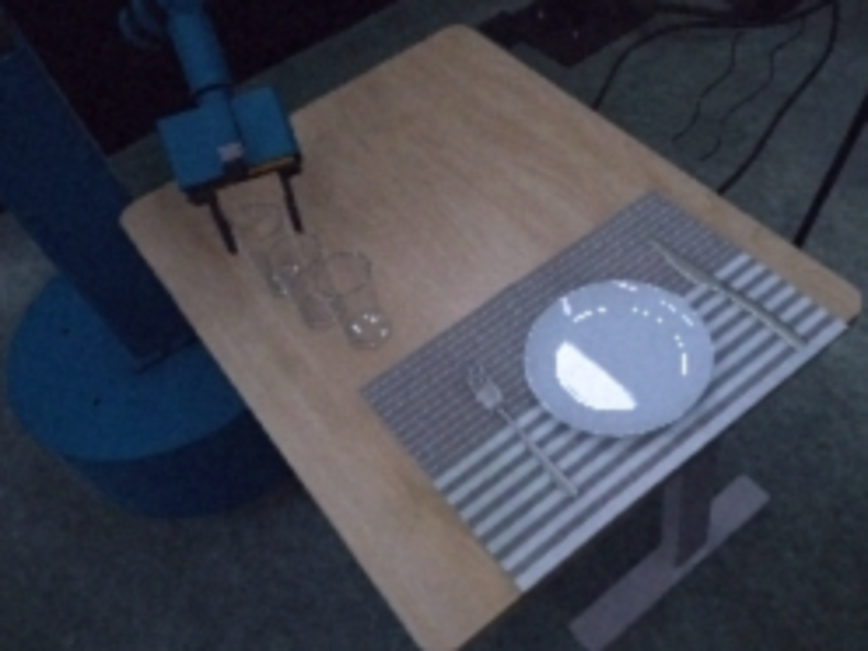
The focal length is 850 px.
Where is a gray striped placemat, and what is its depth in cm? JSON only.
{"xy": [463, 446], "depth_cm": 89.2}
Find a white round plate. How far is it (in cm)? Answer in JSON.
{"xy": [603, 365], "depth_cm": 92.0}
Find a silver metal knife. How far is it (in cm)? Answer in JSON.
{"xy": [733, 295], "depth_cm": 95.9}
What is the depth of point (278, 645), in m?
1.400
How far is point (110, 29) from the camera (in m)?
1.721
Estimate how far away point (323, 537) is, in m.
1.507
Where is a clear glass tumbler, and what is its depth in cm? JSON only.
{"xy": [295, 281], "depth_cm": 93.0}
